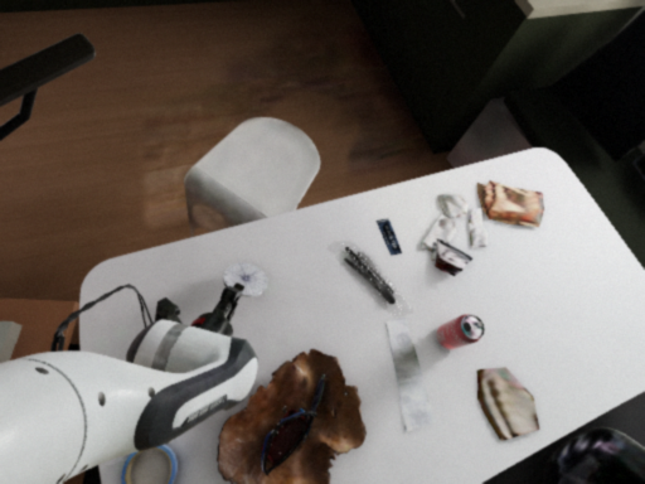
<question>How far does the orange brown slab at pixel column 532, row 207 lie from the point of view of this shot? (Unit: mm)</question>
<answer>roughly 1177mm</answer>
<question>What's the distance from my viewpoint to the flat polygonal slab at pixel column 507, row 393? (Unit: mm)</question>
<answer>roughly 920mm</answer>
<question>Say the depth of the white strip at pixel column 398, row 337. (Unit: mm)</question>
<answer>roughly 938mm</answer>
